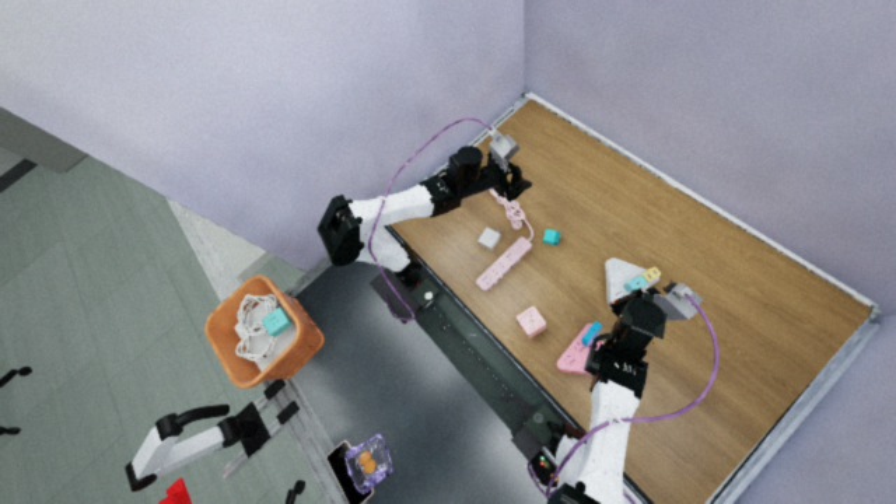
Depth to the phone, please. Answer in mm.
Answer:
897 mm
I need the width of the snack. Answer in mm.
Answer:
114 mm
